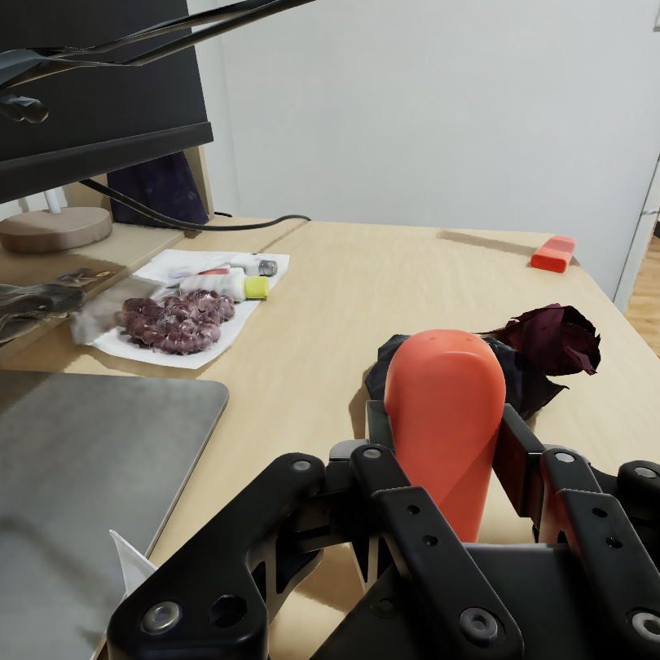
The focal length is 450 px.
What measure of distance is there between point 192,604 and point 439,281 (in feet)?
1.589

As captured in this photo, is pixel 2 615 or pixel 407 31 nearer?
pixel 2 615

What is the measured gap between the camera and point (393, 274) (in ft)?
1.781

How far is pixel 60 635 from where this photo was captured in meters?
0.200

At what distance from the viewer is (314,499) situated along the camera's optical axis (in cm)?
11.1

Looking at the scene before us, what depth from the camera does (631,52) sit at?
3.650 ft

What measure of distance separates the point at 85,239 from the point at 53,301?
20.0cm

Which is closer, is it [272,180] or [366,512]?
[366,512]

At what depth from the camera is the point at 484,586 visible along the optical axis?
7.0 centimetres

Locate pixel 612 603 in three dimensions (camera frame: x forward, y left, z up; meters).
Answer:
(0.066, -0.043, -0.042)

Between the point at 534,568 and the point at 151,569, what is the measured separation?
4.49 inches

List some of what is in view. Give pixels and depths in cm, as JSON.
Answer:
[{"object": "purple cloth", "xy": [543, 336], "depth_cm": 27.7}]

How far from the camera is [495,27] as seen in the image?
3.760 ft

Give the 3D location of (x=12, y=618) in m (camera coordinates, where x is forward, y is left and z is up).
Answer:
(0.207, 0.136, -0.124)

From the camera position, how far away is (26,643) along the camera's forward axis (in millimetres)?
198

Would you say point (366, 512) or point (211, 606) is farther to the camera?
point (366, 512)

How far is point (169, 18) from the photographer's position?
1.069 feet

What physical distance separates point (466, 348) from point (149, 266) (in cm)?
51.0
